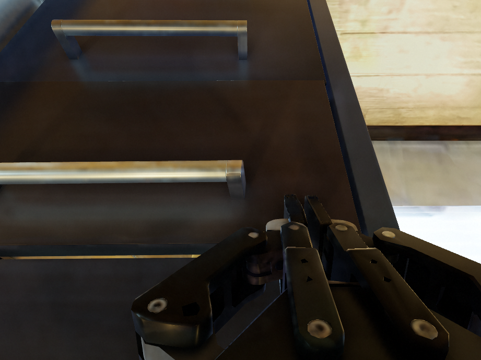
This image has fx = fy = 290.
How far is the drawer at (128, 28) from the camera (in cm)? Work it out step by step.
Real size ~ 31.2 cm
Edges: (20, 27), (314, 32)
Size in the image = sqrt((314 - 20)**2 + (32 - 27)**2) = 294 px
Depth = focal length * real size / size in the image = 290 * 31.2 / 294 = 30.8 cm
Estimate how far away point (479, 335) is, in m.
0.088
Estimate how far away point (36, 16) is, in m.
0.319
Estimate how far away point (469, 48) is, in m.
0.841
